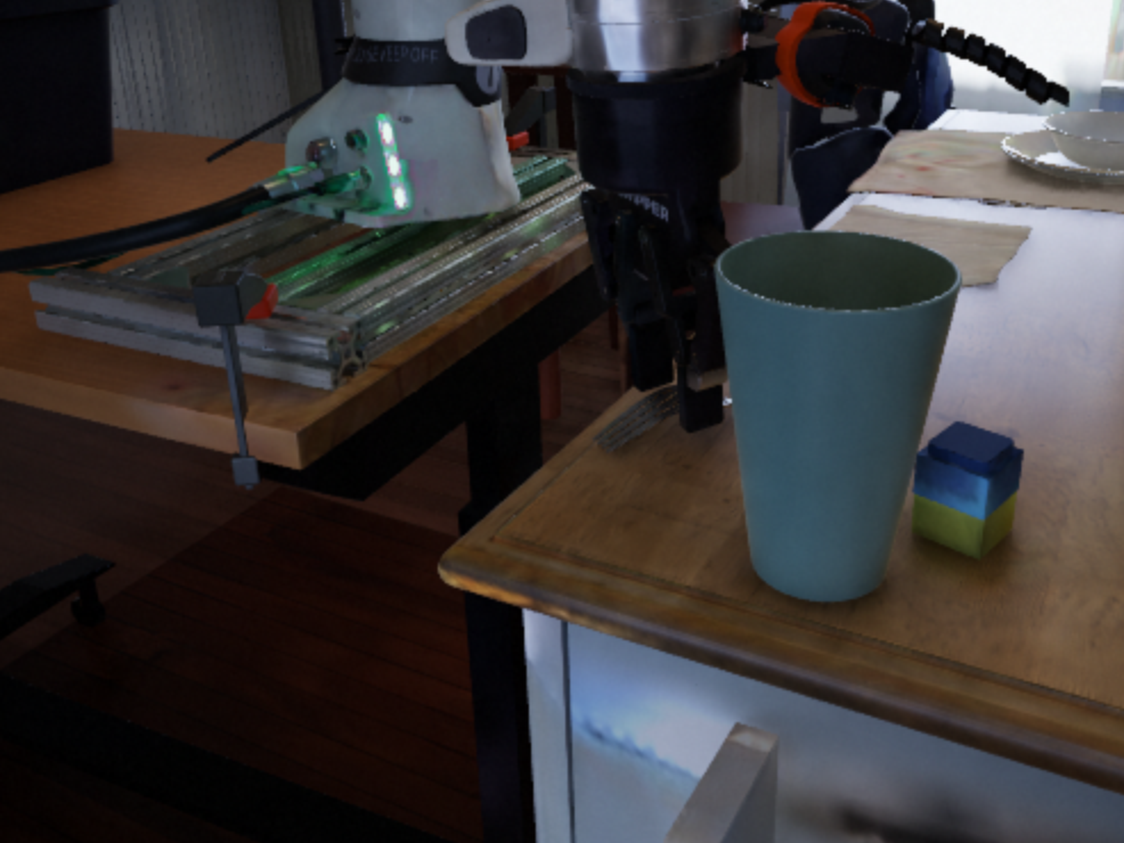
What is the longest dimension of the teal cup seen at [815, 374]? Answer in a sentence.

It's about 14.2 cm long.

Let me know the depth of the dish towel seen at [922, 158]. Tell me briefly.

Looks like 107.0 cm.

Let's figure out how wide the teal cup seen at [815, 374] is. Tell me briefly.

Maybe 7.2 cm.

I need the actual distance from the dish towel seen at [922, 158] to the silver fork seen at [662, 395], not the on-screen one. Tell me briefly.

60.8 cm or so.

